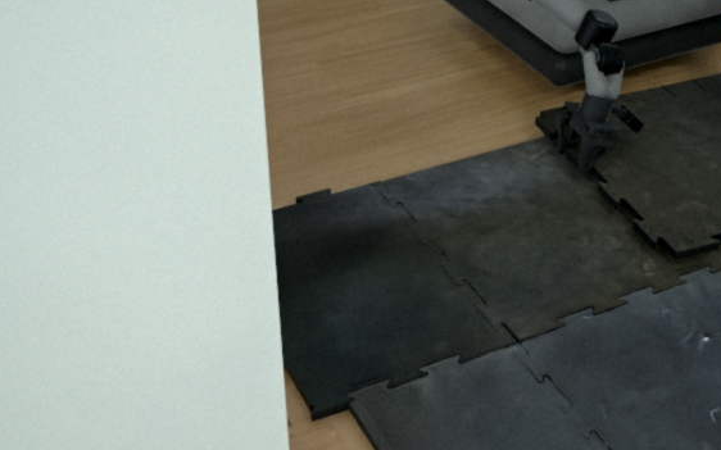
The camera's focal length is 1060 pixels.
Out of point column 406, row 30 and point column 652, row 273, the one further from the camera is point column 406, row 30.
Of the two, point column 178, row 263 and the dark grey floor tile at column 345, row 326, the farther is the dark grey floor tile at column 345, row 326.
Comparing how far point column 373, row 244 and point column 697, row 396 are from the camera, the farther is point column 373, row 244.
Point column 178, row 263 and the dark grey floor tile at column 345, row 326 sit about 2.1 feet from each other.
The camera sees point column 443, row 314 at a depth of 5.5 feet.
In camera coordinates, point column 515, row 290 has a depth of 5.6 feet.
The straight-line distance between point column 373, row 244 and point column 443, row 314 is 0.7 feet.
